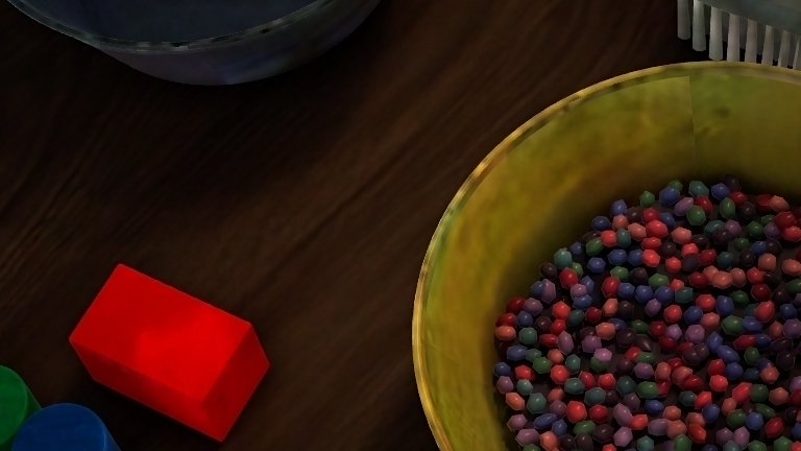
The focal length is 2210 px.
Whats the length of the red block at (160, 363)
In metres, please.

0.060

Where along the depth axis is the red block at (160, 363), counting from the camera, in metres?

0.699

